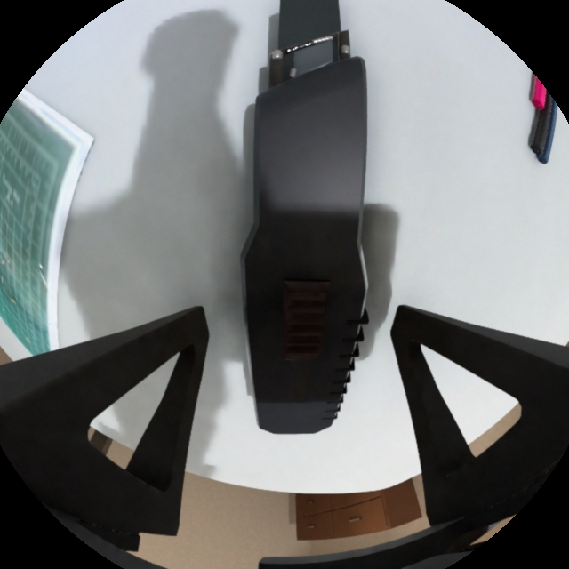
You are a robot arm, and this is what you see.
[request] Check if the black utility knife at (309, 215) is closer to camera than the point at (239, 451).
a. Yes
b. No
[reply] a.
[request] From the point at (368, 254), how far is the black utility knife at (309, 215)?
a. 23 mm
b. 34 mm
[reply] b.
[request] Let me know the depth of the point at (404, 316).
a. 120 mm
b. 72 mm
c. 200 mm
[reply] b.
[request] How far is the point at (228, 233) to the point at (138, 402)?
a. 145 mm
b. 421 mm
c. 85 mm
d. 247 mm
[reply] a.
[request] Would you say the point at (138, 402) sits under 64 mm away from the camera?
a. Yes
b. No
[reply] b.
[request] Is it more than 600 mm from the camera to the point at (372, 506)?
a. Yes
b. No
[reply] a.
